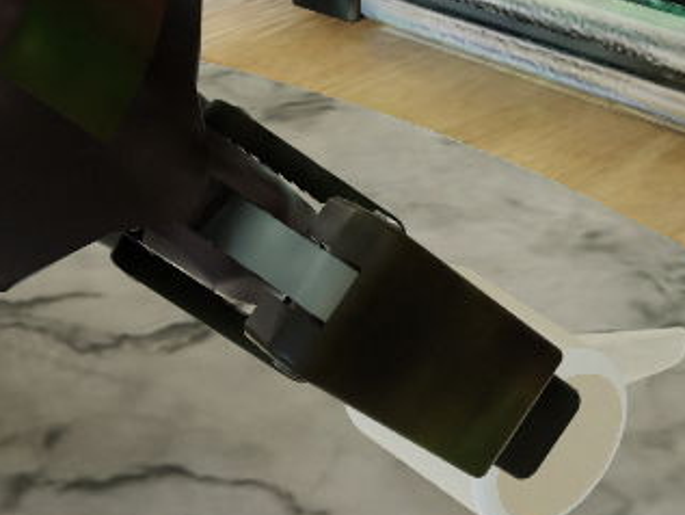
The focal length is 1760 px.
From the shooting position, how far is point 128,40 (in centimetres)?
26.5

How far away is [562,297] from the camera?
490 millimetres

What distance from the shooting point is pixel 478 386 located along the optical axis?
29.3 cm

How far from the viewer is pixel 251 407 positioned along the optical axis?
1.456ft

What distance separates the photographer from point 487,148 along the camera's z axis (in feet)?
2.102

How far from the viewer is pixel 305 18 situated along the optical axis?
75.3 centimetres

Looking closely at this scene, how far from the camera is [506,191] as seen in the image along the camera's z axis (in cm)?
54.6

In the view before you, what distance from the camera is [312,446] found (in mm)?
429
